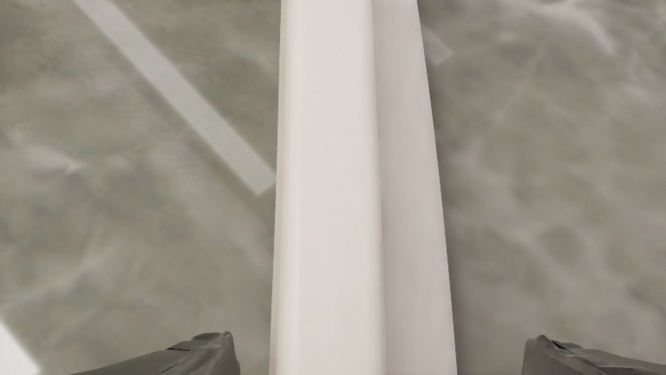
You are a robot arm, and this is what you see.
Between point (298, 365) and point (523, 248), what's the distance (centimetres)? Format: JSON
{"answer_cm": 12.3}
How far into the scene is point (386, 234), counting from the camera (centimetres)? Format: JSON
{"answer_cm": 16.1}
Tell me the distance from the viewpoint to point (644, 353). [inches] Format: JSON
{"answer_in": 7.5}
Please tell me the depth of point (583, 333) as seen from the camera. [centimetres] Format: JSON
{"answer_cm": 18.9}
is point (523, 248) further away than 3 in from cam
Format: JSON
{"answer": true}
